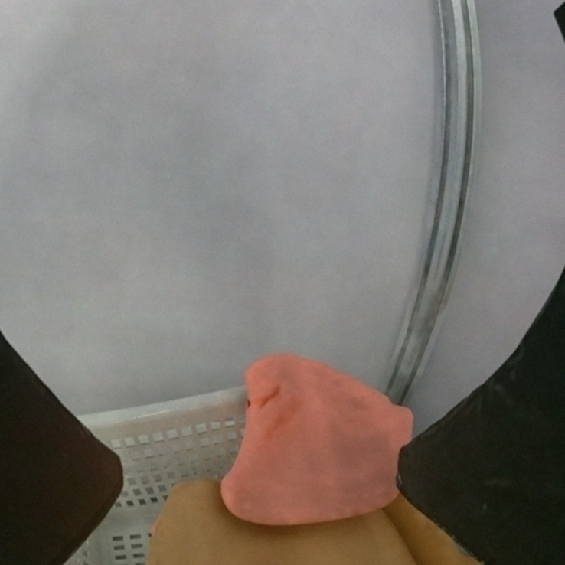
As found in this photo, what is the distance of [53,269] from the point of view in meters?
0.22

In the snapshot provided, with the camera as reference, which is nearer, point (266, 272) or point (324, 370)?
point (324, 370)

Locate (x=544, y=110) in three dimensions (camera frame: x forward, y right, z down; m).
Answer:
(0.132, 0.194, -0.118)

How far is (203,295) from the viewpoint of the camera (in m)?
0.26

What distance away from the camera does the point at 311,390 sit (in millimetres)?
168

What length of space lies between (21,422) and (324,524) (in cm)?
15.9

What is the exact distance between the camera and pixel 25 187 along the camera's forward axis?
17.9 centimetres

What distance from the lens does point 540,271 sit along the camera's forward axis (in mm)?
165

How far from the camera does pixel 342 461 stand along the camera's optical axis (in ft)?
0.42

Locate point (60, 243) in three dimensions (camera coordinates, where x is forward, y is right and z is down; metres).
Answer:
(0.209, -0.192, -0.033)

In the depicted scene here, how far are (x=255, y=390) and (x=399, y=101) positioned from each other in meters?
0.25

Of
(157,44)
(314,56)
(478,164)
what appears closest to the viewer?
(157,44)

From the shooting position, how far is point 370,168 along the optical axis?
235 millimetres

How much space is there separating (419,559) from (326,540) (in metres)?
0.07

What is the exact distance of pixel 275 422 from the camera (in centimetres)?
15.5

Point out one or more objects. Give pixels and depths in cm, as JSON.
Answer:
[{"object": "white laundry basket", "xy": [134, 421], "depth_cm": 16.5}]

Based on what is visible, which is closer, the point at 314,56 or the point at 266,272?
the point at 314,56

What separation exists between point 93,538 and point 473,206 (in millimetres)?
428
